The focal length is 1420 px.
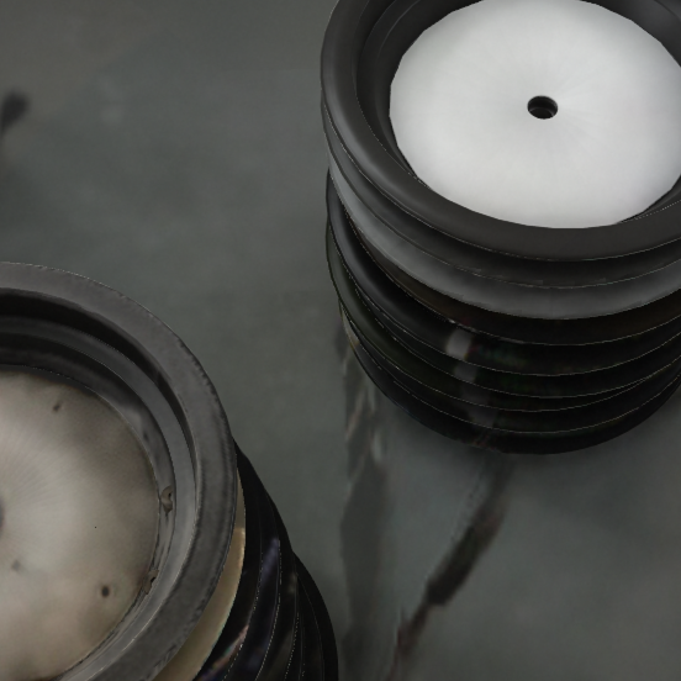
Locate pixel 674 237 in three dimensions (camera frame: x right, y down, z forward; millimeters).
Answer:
(94, -29, 401)

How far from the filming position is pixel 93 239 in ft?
1.92

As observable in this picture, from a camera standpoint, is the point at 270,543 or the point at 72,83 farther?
the point at 72,83

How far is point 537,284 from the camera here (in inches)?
16.21

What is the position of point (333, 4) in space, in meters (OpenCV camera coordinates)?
(-0.003, -0.154, 0.652)

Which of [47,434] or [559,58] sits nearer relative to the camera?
[47,434]

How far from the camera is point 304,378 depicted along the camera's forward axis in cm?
55.3

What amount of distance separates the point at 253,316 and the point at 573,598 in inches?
6.53

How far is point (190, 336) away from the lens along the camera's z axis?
1.845 feet

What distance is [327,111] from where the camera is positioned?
0.42 m

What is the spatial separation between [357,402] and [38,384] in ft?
0.58

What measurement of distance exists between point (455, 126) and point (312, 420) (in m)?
0.15

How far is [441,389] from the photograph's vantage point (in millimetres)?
482

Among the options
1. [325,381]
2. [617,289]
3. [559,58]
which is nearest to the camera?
[617,289]

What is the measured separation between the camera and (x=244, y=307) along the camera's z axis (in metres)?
0.57

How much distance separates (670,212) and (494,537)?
16.3 centimetres

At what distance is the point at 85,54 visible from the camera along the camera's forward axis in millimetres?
636

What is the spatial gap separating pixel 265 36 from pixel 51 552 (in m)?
0.34

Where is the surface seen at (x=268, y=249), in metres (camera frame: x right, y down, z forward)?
(-0.030, -0.037, 0.583)

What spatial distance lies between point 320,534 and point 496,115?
16.9 cm

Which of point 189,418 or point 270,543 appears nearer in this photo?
point 189,418

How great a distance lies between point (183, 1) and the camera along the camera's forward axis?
65.3cm

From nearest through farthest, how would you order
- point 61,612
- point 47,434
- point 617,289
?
point 61,612
point 47,434
point 617,289
